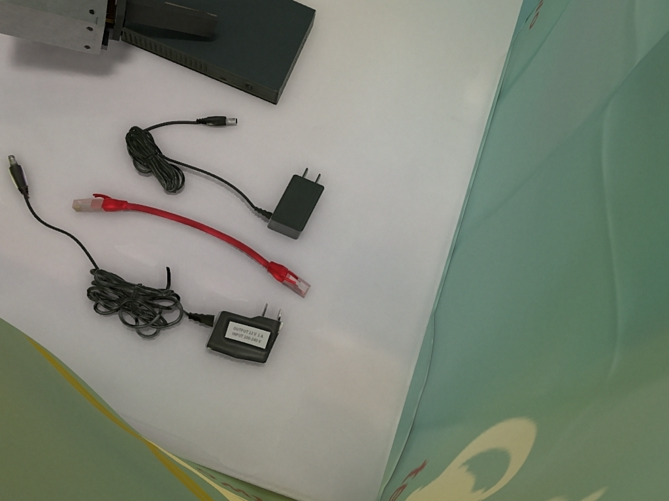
camera depth of the red network cable located at column 153, row 212 ... 0.55 m.
the small black power adapter located at column 298, row 194 depth from viewpoint ... 0.56 m.
the spot at pixel column 120, row 33 distance from viewpoint ... 0.54 m.
